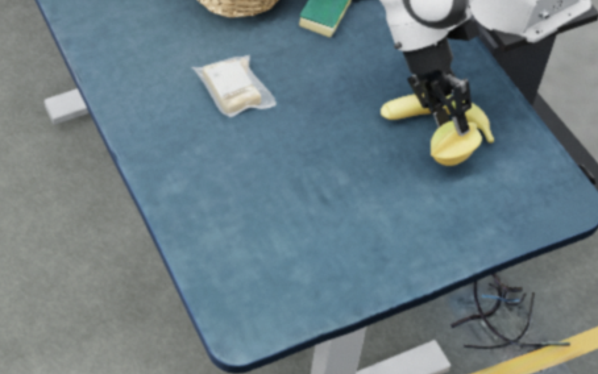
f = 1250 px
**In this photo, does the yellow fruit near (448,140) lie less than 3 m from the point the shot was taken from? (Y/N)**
Y.

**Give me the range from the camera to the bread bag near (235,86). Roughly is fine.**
Looks like 2.2 m.

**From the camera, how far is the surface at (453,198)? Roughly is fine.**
The depth is 2.1 m.

